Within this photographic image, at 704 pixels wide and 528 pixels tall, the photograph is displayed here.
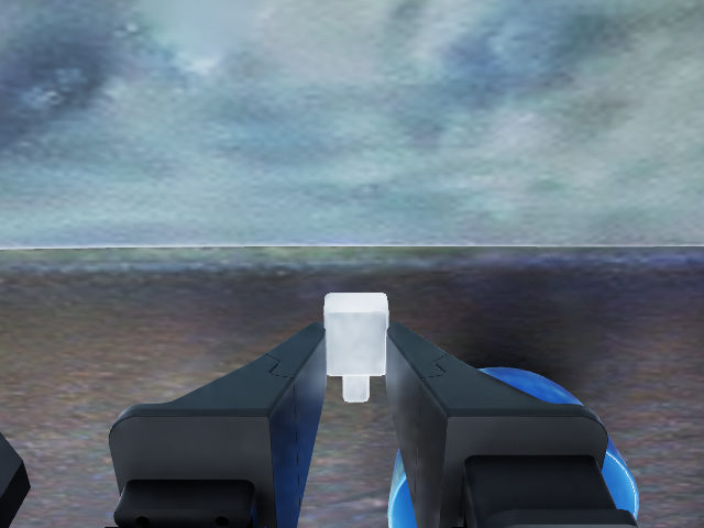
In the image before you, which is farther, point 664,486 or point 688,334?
point 664,486

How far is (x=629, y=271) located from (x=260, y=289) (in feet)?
0.451

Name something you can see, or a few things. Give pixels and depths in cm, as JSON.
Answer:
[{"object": "small white block", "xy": [363, 359], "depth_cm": 18.8}]

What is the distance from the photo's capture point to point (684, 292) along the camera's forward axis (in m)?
0.256

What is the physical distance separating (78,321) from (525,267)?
0.174 meters

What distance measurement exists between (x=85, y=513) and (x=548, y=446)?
0.275 metres

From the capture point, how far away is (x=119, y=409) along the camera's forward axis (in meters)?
0.294

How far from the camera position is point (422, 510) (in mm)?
146

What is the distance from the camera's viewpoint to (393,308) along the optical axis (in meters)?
0.264

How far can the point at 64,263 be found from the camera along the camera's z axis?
258 millimetres

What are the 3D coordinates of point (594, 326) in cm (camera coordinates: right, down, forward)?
(9.4, 2.4, 26.5)

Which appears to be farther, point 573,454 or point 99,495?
point 99,495

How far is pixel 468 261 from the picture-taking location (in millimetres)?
252

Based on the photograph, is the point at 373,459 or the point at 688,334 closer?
the point at 688,334

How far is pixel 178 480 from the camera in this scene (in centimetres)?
12.6

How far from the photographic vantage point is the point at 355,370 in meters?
0.189

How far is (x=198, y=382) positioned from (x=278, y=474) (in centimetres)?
16.2

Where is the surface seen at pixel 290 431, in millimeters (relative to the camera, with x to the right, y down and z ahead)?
(-12, 34, 140)
